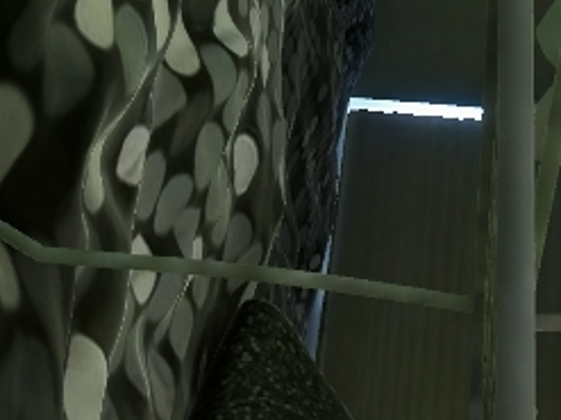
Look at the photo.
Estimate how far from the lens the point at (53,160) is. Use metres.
about 0.527 m

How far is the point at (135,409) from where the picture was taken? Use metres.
about 0.721 m

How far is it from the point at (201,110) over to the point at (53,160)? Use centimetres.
about 26.2 cm

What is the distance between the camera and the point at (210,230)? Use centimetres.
about 86.2 cm

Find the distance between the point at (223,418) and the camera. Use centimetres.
about 83.4 cm

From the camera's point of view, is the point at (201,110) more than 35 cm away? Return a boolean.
true

